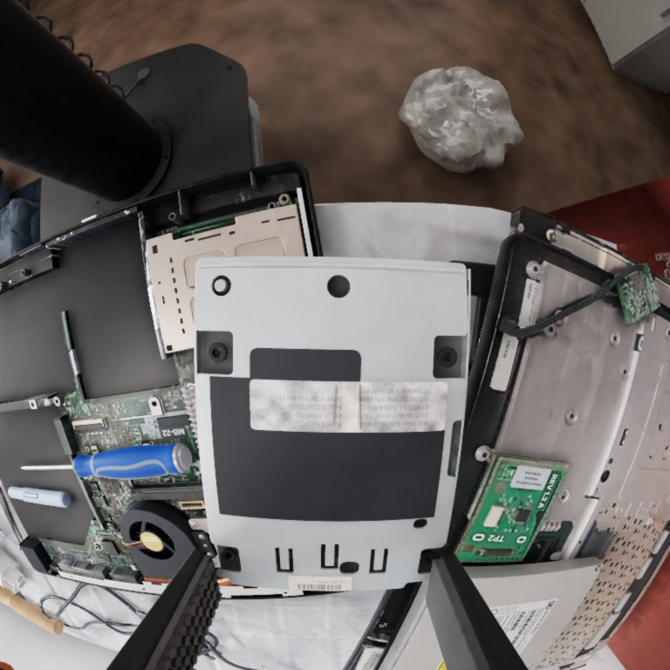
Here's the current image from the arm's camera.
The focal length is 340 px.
1. How far do the fingertips need to slide left or right to match up with the blue screwdriver?
A) right: 0.13m
B) left: 0.13m
B) left: 0.13m
2. Must the jaws be moved left so they line up with the small green circuit board near (637, 300)?
A) Yes
B) No
B) No
3. For the black power cord near (68, 601), what's the left/right correction for the gripper?
A) right: 0.26m
B) left: 0.26m
B) left: 0.26m
4. How far do you have to raise or lower the gripper, in its own frame, to point straight at the small green circuit board near (637, 300)?
A) down: 0.10m
B) up: 0.10m
B) up: 0.10m
5. How far forward, along the gripper's axis, is the small green circuit board near (637, 300) from the tips of the jaws?
A) 0.08m
B) 0.04m
B) 0.04m
6. Question for the scene: gripper goes 0.05m ahead in its facing direction — is the blue screwdriver still beyond it?
A) No
B) Yes
B) Yes
7. At what distance from the camera does the black power cord near (68, 601) appear?
A) 0.10m
B) 0.03m
C) 0.19m
D) 0.05m
C) 0.19m
